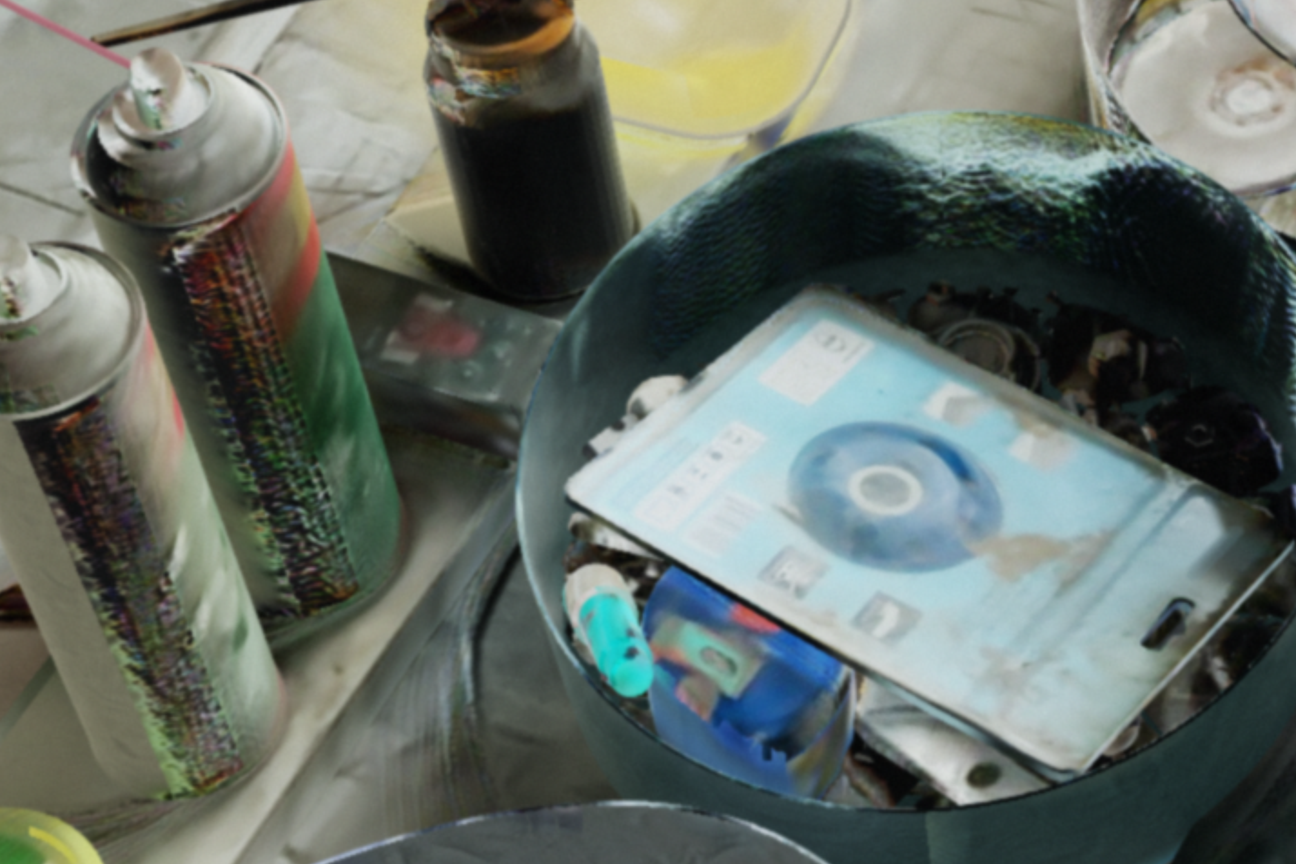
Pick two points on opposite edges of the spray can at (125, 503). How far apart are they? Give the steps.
Physical span ≈ 6.4 cm
Edge pixels: (7, 557), (203, 469)
Span in the image = √((203 - 7)² + (557 - 469)²) = 215 px
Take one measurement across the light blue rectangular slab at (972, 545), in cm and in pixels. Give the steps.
Physical span ≈ 20.4 cm
Edge pixels: (681, 389), (1186, 661)
Span in the image = √((1186 - 681)² + (661 - 389)²) = 574 px
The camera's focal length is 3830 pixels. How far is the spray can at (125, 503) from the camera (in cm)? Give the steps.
Distance from the camera = focal length · physical span / span in the image = 3830 · 6.4 / 215 = 114.0 cm
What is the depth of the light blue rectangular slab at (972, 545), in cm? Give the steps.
Distance from the camera = focal length · physical span / span in the image = 3830 · 20.4 / 574 = 136.1 cm
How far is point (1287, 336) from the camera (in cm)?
132.6
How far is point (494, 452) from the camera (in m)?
1.35
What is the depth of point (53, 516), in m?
1.15
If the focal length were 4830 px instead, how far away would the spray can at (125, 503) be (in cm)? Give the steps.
Distance from the camera = focal length · physical span / span in the image = 4830 · 6.4 / 215 = 143.8 cm
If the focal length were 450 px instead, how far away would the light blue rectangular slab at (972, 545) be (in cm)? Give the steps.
Distance from the camera = focal length · physical span / span in the image = 450 · 20.4 / 574 = 16.0 cm
